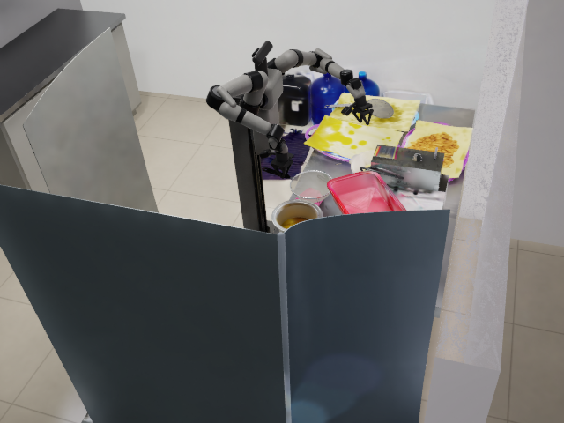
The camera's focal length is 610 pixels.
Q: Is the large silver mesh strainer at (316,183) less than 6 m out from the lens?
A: Yep
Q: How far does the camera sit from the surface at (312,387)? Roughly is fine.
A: 2.0 m
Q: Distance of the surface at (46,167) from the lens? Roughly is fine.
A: 2.2 m
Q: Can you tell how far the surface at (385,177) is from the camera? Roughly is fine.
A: 2.6 m
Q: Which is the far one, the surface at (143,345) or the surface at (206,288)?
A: The surface at (143,345)
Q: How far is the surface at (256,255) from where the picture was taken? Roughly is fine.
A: 1.6 m
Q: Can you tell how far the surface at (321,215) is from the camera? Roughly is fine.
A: 2.7 m
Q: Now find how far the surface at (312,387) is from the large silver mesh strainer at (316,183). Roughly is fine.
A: 1.0 m
